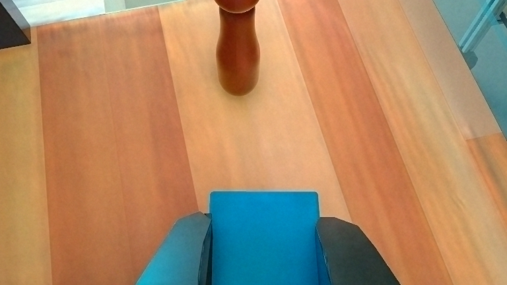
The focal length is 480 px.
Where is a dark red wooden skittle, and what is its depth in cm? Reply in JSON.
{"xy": [237, 43], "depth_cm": 18.7}
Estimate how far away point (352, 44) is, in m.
0.236
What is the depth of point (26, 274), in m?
0.186
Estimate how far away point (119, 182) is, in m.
0.203
